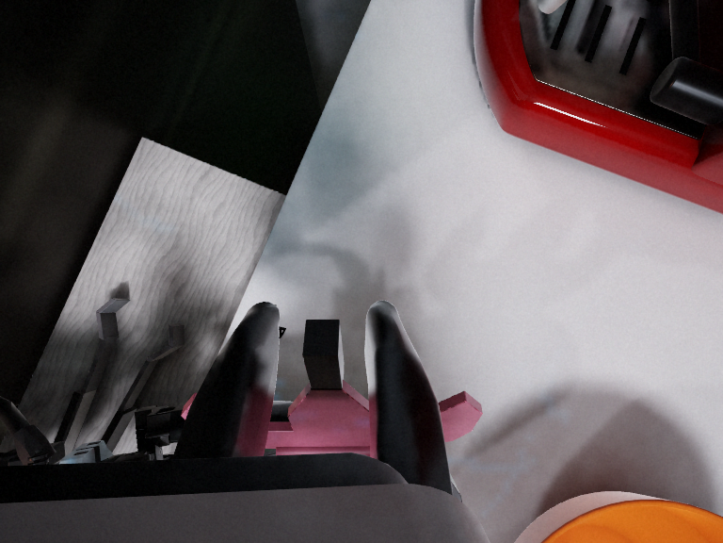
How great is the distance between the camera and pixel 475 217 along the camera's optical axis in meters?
0.272

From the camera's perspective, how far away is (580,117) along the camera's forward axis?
23.3 cm

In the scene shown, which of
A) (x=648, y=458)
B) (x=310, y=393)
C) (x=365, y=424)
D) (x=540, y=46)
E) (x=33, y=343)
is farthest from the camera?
(x=33, y=343)

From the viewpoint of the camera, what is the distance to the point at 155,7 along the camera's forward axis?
0.925 ft

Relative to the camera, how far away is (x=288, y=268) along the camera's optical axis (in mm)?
271

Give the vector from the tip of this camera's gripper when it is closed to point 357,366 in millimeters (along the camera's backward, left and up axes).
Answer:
(-127, -10, -47)

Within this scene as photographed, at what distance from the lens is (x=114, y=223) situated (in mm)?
307

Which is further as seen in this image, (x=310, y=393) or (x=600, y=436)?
(x=600, y=436)

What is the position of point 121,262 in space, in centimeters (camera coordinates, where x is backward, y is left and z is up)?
(-30.5, 17.3, 0.6)

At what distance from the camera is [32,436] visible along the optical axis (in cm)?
15.6

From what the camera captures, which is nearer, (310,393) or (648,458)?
(310,393)

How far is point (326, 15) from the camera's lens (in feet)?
2.052

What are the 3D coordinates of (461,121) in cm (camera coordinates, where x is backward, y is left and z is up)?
(-27.7, -6.6, 9.9)

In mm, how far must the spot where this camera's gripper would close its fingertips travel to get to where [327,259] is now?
134

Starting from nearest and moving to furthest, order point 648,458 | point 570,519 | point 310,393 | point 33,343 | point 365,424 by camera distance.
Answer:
point 310,393, point 365,424, point 570,519, point 648,458, point 33,343

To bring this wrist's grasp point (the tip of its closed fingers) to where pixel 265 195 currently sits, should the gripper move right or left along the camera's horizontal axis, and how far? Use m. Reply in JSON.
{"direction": "left", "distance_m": 0.058}

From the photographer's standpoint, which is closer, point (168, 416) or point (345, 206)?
point (168, 416)

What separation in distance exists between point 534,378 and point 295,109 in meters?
0.515

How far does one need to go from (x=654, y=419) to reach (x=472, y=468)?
0.118m

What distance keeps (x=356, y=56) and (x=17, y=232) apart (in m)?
0.235

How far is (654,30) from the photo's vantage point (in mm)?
233

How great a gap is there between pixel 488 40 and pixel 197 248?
0.763 feet

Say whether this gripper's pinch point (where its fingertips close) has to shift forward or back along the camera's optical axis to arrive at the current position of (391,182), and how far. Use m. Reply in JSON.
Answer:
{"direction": "forward", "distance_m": 0.135}

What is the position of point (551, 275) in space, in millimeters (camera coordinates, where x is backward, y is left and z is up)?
(-269, -121, -3)

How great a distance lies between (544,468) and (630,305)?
11.6 centimetres

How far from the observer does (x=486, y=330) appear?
0.267 m

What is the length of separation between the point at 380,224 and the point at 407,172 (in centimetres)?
3.9
